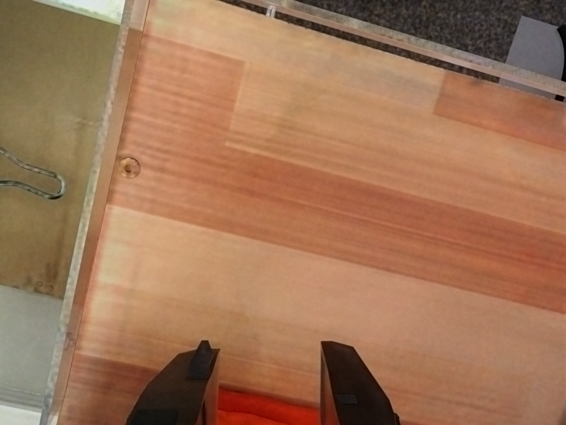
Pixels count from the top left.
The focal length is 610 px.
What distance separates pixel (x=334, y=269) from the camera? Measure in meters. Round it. about 0.23 m
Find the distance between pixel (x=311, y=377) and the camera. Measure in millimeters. about 235 mm
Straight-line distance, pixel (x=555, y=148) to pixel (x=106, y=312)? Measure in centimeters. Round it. about 17 cm
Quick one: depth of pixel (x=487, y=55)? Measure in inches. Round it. about 29 in
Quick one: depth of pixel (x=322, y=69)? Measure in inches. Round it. about 8 in
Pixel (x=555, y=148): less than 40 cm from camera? yes
